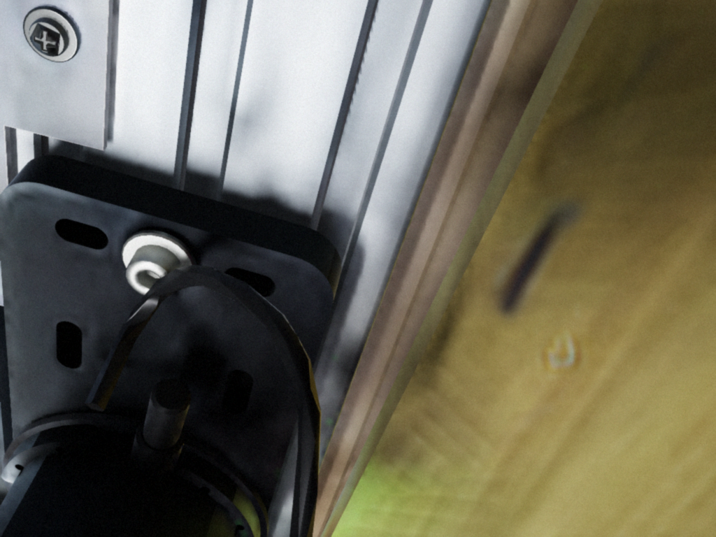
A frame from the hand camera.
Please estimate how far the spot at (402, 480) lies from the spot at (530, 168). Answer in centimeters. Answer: 10.7 centimeters.
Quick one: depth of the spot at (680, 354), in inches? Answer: 6.9 inches.
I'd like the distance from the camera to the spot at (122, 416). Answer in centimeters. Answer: 19.5 centimeters.
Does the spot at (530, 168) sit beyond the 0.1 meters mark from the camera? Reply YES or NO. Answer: YES.
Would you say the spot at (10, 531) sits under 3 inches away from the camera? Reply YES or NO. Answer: NO.
